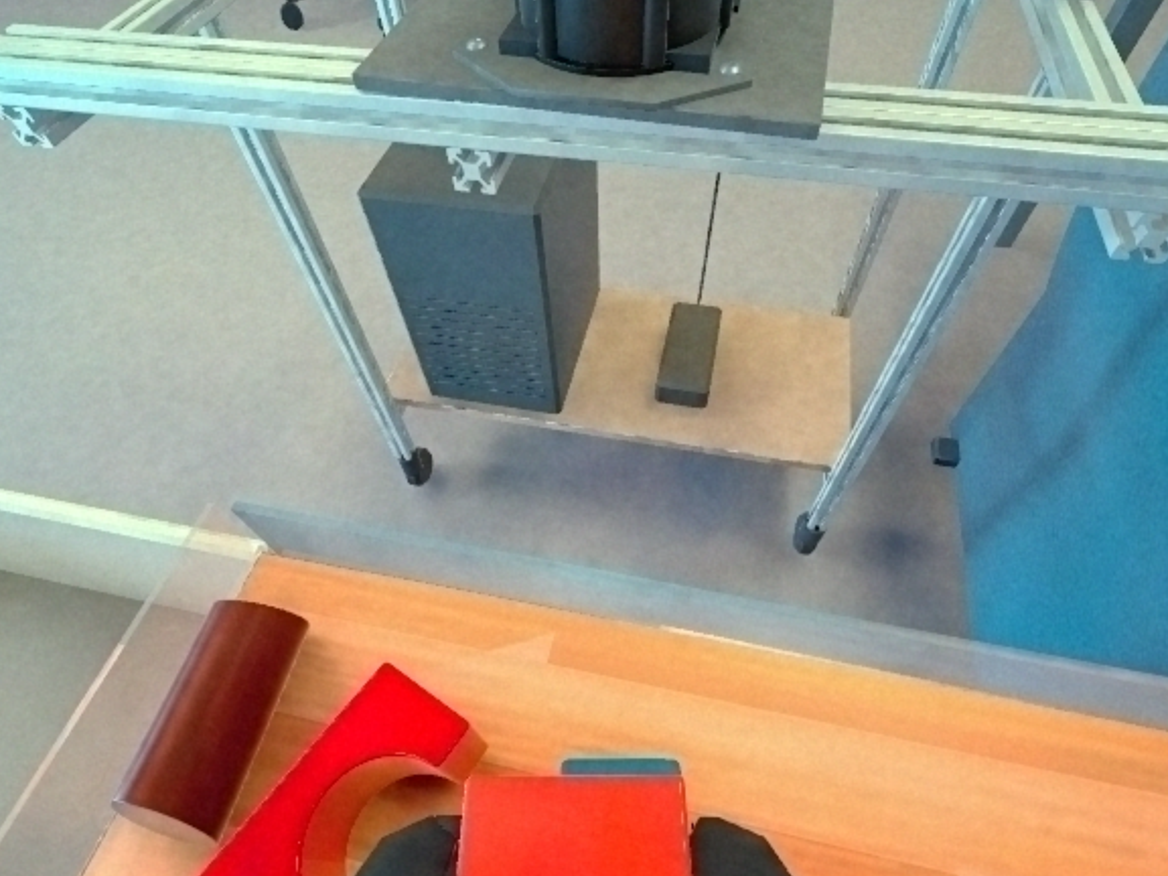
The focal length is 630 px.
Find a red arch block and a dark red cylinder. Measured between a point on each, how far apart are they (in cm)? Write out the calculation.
Red arch block: at (370, 741), depth ≈ 15.2 cm
Dark red cylinder: at (183, 745), depth ≈ 15.6 cm
Difference across the image ≈ 4.8 cm
Depth difference = 15.6 − 15.2 = 0.4 cm
Straight-line distance = √(difference across the image² + depth difference²) = √(4.8² + 0.4²) = 4.8 cm
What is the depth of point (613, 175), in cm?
127.6
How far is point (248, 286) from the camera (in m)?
1.120
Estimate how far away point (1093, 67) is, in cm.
29.8
